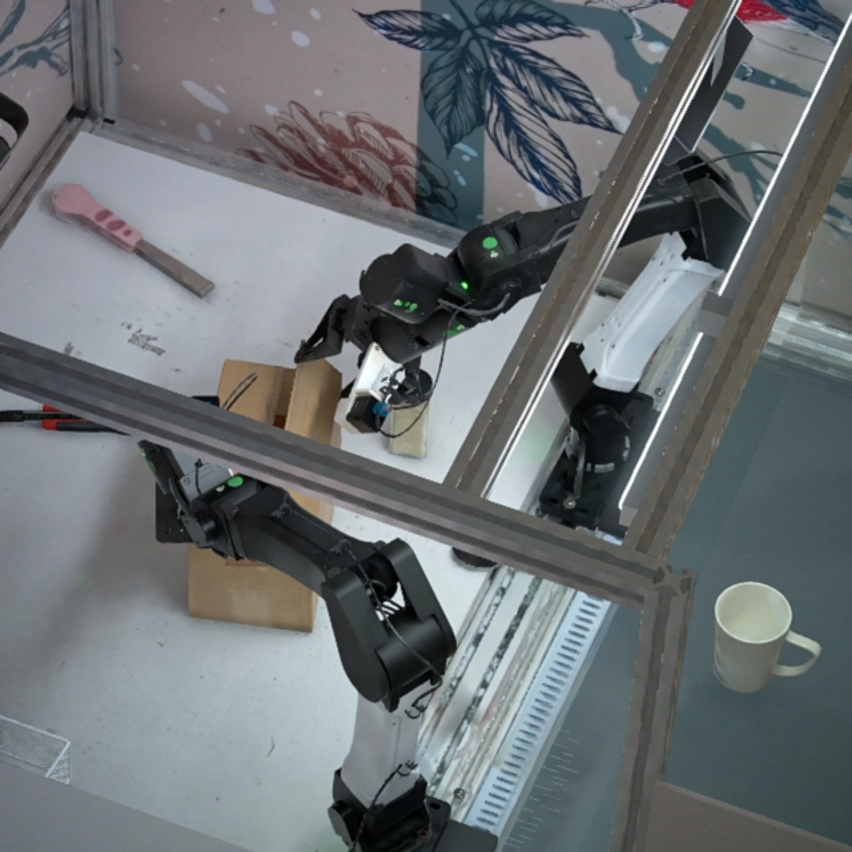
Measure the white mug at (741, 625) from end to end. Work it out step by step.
Real span ≈ 11.1 cm
Endpoints: (720, 595), (778, 676)
Span in pixels = √((778 - 720)² + (676 - 595)²) = 100 px
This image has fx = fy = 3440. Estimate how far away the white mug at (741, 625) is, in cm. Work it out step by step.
Depth = focal length · real span / span in pixels = 3440 · 11.1 / 100 = 381.8 cm
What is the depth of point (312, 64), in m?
4.03
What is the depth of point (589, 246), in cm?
269.2
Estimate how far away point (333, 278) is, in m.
4.02
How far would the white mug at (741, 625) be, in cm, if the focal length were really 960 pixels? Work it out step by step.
Depth = focal length · real span / span in pixels = 960 · 11.1 / 100 = 106.6 cm
